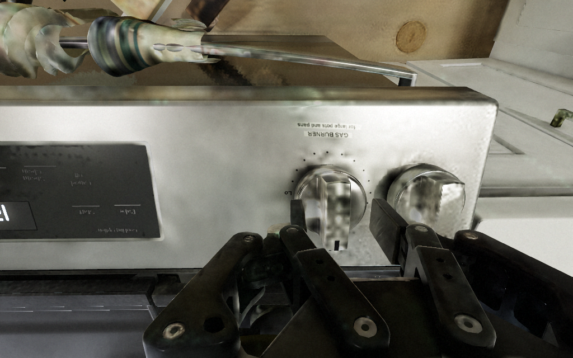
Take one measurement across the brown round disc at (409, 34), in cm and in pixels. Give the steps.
True size ≈ 10.3 cm
Edge pixels: (401, 26), (421, 46)
Size in pixels = √((421 - 401)² + (46 - 26)²) = 28 px
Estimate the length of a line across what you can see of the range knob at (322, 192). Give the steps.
True size ≈ 5.2 cm
Edge pixels: (306, 173), (353, 228)
Size in pixels = √((353 - 306)² + (228 - 173)²) = 72 px
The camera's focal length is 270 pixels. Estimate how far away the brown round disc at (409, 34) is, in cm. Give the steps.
Depth = focal length × true size / size in pixels = 270 × 10.3 / 28 = 99.3 cm
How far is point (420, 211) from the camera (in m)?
0.188
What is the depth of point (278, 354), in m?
0.066
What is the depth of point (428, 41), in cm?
97.5
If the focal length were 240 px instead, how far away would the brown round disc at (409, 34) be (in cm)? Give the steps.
Depth = focal length × true size / size in pixels = 240 × 10.3 / 28 = 88.3 cm
